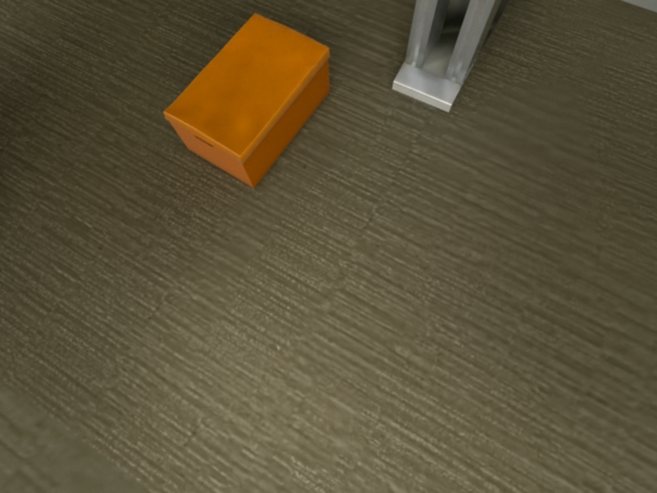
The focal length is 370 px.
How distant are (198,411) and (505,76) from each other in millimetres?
1281

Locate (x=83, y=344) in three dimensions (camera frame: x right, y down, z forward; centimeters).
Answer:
(-61.7, 24.6, 93.8)

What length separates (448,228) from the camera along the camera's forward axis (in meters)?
1.001

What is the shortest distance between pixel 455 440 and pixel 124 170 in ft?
3.720

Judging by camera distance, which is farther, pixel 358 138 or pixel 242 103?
pixel 358 138

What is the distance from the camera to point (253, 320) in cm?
94.1

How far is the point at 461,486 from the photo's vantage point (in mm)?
810

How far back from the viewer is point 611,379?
0.867 metres

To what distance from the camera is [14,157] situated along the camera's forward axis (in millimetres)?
1124

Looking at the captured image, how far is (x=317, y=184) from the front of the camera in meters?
1.057

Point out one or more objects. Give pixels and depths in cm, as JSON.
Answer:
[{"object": "orange box lid", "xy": [242, 111], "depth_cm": 95.1}]

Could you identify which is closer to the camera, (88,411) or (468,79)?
(88,411)

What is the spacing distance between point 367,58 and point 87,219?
0.972 meters

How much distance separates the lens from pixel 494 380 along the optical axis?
876mm

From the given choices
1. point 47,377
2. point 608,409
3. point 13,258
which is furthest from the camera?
point 13,258

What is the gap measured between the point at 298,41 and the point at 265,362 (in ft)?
2.780

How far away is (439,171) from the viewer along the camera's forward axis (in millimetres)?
1056

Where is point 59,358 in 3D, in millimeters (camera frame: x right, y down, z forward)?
(-672, 279, 929)
